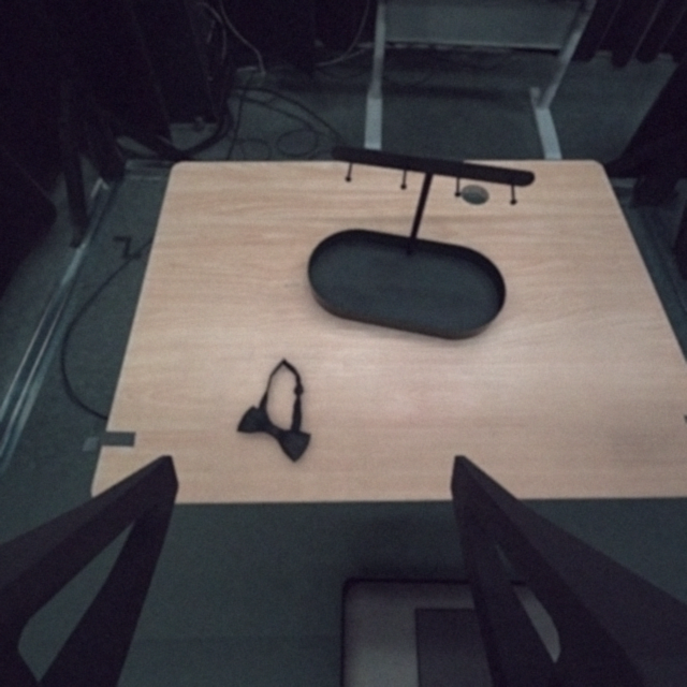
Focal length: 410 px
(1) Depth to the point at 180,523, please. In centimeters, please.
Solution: 106.1 centimeters
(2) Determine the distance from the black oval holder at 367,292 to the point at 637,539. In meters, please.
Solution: 1.021 meters
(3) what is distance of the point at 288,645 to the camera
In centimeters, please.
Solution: 94.8 centimeters
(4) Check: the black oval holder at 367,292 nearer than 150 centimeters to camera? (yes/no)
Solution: yes
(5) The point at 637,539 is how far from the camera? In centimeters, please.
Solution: 105.1 centimeters
